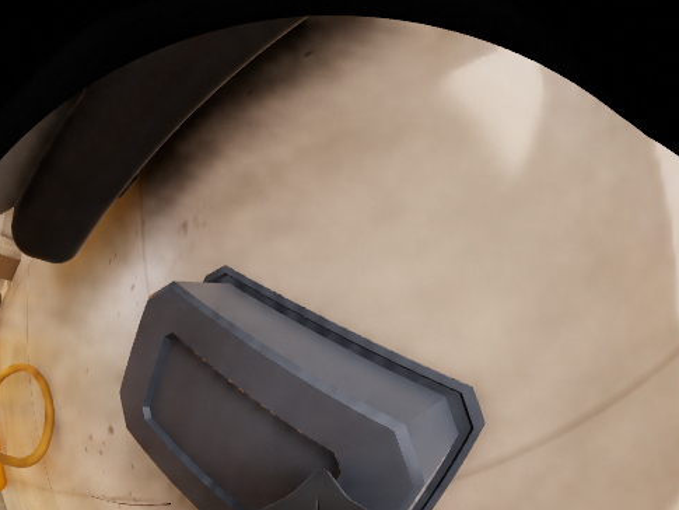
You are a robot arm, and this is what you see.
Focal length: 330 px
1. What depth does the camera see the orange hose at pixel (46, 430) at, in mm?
258 mm.
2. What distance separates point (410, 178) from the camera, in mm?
174 mm.
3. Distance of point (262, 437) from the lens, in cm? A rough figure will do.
11 cm.
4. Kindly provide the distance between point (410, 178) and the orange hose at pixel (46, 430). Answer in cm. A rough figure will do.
50 cm.
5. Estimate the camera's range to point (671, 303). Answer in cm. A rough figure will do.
10 cm.
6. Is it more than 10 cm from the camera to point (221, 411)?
Yes.
